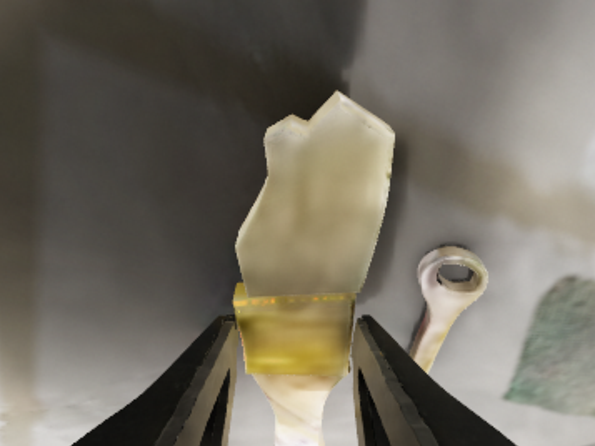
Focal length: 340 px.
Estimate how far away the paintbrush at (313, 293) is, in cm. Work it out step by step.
Actual span ~ 2.9 cm
Edges: (243, 278), (354, 302)
Span in pixels = sqrt((354 - 243)**2 + (302 - 278)**2) = 114 px
Distance from the camera = focal length * actual span / span in pixels = 340 * 2.9 / 114 = 8.6 cm
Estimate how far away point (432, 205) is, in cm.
12.1
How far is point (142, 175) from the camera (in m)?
0.113
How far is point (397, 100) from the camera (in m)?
0.102
